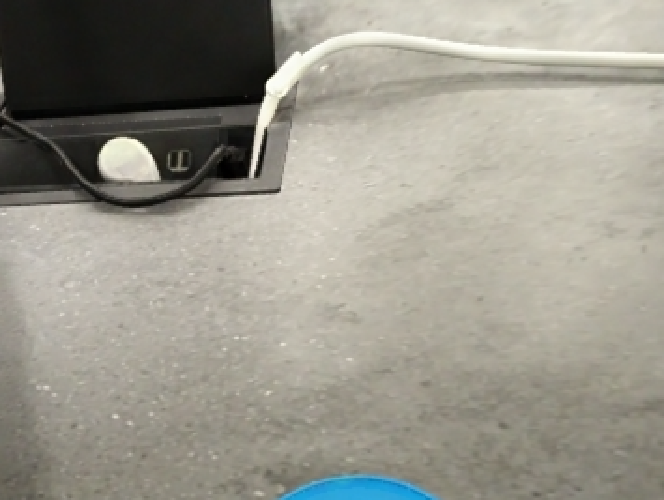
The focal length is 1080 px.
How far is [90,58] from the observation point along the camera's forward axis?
762 mm

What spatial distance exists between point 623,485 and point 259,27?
40.8 centimetres

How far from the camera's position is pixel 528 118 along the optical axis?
0.69m

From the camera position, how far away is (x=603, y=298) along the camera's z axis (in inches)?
22.32

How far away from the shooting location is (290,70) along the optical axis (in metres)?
0.72

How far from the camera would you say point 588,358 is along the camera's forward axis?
53.7cm

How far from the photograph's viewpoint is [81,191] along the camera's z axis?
683mm

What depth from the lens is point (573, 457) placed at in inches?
19.39

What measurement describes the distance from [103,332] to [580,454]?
0.843 ft

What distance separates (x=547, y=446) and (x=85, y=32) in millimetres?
446

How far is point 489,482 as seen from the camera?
1.595ft

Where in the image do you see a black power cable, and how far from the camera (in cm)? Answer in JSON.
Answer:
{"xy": [232, 158], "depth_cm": 69.9}

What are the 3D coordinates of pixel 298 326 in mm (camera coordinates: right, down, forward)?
(-18, 41, 573)

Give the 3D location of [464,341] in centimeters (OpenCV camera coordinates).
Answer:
(6.6, 4.7, 55.3)

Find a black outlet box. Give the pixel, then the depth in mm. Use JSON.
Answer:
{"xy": [187, 10], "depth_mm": 748}
